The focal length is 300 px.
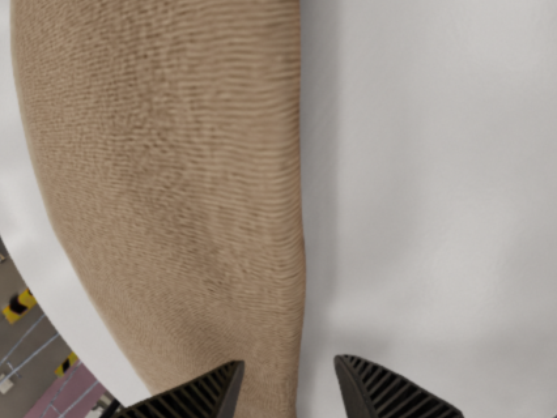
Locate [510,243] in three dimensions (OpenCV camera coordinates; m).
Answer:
(0.076, 0.013, 0.077)

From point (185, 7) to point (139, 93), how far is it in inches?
1.24

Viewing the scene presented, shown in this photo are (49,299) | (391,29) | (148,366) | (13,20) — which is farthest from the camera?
(49,299)

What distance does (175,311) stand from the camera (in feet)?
0.46

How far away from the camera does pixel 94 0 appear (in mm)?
67

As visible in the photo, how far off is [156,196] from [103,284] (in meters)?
0.10

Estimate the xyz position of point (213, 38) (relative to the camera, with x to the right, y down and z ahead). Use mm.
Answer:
(-16, -40, 62)

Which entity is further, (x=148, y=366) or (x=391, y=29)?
(x=148, y=366)

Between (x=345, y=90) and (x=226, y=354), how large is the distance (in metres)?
0.14

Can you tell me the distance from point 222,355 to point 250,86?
0.14m

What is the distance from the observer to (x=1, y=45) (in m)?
0.11

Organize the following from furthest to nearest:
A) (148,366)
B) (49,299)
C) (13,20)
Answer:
1. (49,299)
2. (148,366)
3. (13,20)

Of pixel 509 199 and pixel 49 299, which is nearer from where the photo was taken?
pixel 509 199

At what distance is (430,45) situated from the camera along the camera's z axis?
60 millimetres

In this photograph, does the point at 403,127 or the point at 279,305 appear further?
the point at 279,305

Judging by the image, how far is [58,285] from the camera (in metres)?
0.23

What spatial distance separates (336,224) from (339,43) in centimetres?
5.5

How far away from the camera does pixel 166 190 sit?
0.319 ft

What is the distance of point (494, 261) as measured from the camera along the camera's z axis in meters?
0.08

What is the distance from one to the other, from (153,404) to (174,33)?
4.13 inches

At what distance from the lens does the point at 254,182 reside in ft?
0.26

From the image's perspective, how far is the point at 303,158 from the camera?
0.288 ft

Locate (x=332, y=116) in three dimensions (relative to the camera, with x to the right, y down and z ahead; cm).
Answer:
(1.5, -2.6, 7.9)
